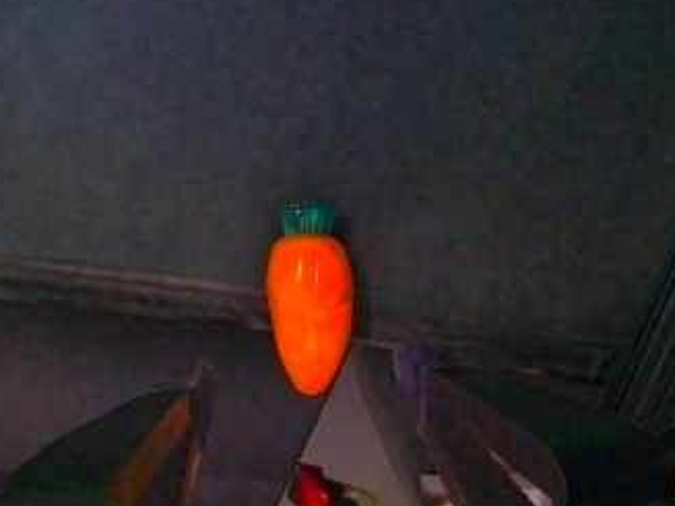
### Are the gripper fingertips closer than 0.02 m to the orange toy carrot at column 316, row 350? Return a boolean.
false

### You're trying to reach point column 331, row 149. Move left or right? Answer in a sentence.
To line up with point column 331, row 149, the gripper must shift right.

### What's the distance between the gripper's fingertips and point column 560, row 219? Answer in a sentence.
Right now, point column 560, row 219 is 0.147 m from the gripper tips.

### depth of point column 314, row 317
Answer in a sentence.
Measured from the camera, point column 314, row 317 is 0.176 m away.

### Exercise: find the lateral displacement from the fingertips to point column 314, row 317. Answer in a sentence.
The arm's lateral step to align the jaws with point column 314, row 317 is 0.007 m right.

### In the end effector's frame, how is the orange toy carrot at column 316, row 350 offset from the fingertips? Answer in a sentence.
The fingertips will meet the orange toy carrot at column 316, row 350 after a gripper-frame move of 0.008 m right, 0.016 m down and 0.027 m forward.

